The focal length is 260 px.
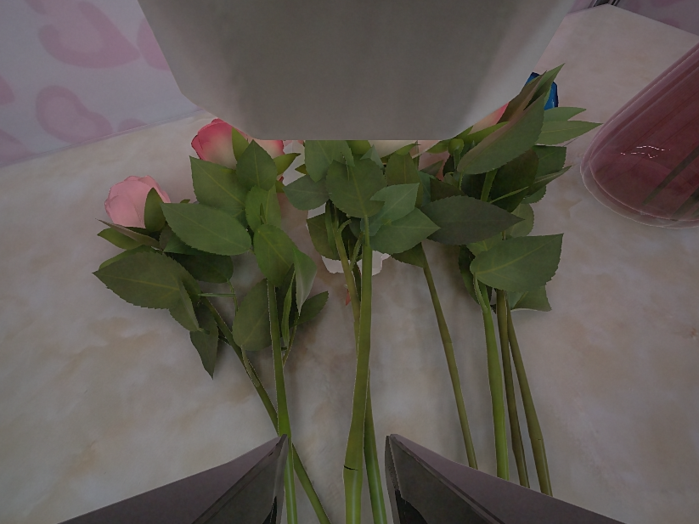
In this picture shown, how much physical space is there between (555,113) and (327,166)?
0.628ft

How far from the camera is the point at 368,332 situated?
4.94 inches

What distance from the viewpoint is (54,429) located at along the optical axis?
0.132 metres

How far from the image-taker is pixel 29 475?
12.2cm

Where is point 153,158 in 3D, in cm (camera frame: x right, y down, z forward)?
(-19.8, -10.4, 24.2)

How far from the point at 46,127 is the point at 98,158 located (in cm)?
8.4

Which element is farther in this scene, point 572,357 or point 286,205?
point 286,205

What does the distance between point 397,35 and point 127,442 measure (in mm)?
203

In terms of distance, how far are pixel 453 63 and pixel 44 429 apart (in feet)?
0.778

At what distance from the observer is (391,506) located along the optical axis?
75 mm

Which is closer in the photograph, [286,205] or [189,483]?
[189,483]

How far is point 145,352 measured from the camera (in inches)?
6.05

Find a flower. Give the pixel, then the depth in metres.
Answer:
[533,301], 0.173 metres

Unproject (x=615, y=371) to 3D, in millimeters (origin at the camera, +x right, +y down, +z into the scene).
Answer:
(150, 62, 160)

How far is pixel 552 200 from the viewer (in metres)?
0.224

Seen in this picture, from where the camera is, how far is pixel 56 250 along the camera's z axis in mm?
187

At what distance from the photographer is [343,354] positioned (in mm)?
158

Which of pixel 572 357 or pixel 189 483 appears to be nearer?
pixel 189 483
